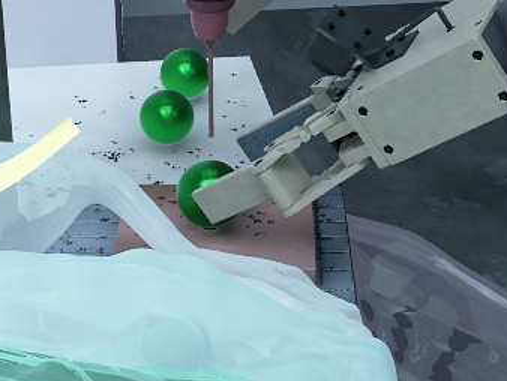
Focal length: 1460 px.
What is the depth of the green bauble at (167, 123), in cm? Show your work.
Physical span ≈ 3.8 cm
Endpoints: (167, 90), (167, 145)
Apparent span = 145 − 90 = 55 px
Distance from the camera = focal length × physical span / apparent span = 1460 × 3.8 / 55 = 100.9 cm
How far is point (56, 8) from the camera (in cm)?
207.8
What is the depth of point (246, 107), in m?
1.08
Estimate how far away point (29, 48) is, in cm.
209.8
